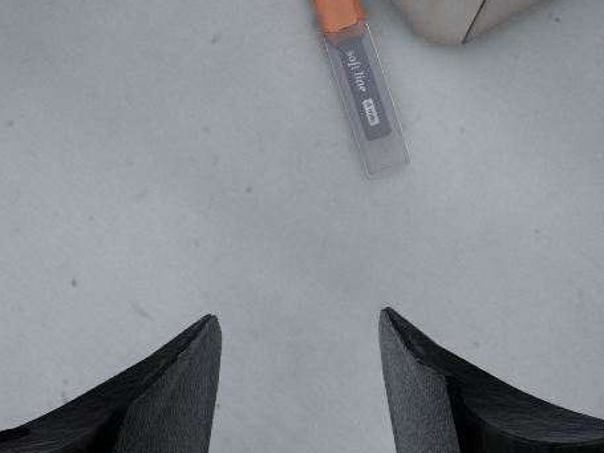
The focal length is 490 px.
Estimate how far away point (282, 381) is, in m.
0.248
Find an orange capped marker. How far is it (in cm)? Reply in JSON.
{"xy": [364, 64], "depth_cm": 25.8}
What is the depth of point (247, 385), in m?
0.247
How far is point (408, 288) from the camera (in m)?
0.258
